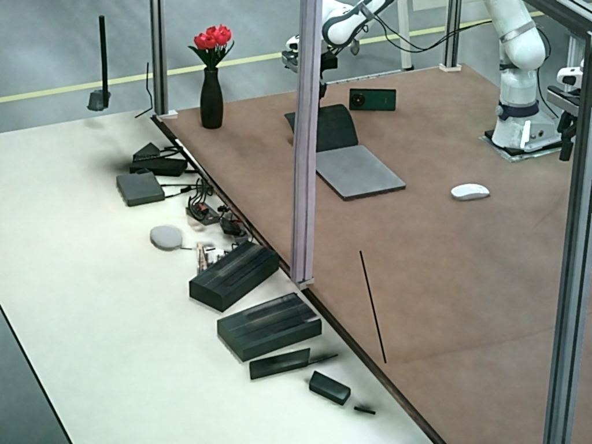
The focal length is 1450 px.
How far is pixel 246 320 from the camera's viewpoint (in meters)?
3.646

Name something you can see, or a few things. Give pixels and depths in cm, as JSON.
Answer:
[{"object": "laptop", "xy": [361, 173], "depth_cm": 444.0}, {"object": "dark rectangular box", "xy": [270, 367], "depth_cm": 351.2}, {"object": "red tulip bouquet", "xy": [215, 38], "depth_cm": 462.5}, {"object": "black vase", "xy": [211, 121], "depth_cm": 472.4}]

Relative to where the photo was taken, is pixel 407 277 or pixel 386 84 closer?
pixel 407 277

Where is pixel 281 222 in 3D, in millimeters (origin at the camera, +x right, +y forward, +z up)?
(-41, 4192, -3)

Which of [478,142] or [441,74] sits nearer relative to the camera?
[478,142]

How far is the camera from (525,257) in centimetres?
403.3

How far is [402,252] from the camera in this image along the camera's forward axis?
4.048 meters

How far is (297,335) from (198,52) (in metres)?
1.396

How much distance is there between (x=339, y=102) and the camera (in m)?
4.944

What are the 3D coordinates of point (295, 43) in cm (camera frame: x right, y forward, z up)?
(-0.3, 454.9, 56.0)

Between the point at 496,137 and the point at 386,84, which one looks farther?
the point at 386,84

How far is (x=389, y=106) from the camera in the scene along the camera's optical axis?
4879 mm

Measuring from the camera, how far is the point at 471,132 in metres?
4.745

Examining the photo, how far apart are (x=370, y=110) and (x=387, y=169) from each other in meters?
0.469

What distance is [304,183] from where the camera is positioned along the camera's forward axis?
3.738 meters

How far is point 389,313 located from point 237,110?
134.0 cm

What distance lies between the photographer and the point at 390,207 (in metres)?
4.281

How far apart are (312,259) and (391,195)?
0.586 m
